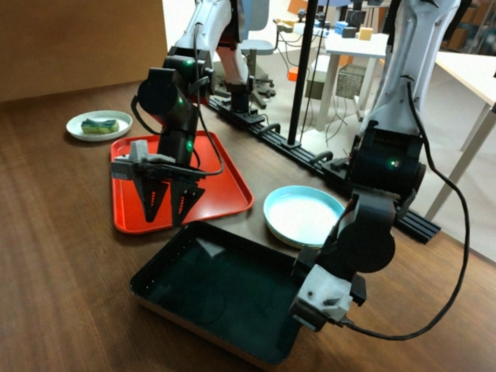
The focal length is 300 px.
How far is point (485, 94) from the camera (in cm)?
147.6
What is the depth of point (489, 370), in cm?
43.8
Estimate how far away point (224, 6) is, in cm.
57.7
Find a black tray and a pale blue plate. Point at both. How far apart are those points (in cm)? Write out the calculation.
Black tray: pixel (242, 273), depth: about 53.2 cm
Pale blue plate: pixel (293, 213), depth: about 66.2 cm
Gap in the image plane: about 15.1 cm
Depth gap = 66.2 - 53.2 = 13.0 cm
Distance = sqrt(gap in the image plane^2 + depth gap^2) = sqrt(15.1^2 + 13.0^2) = 19.9 cm
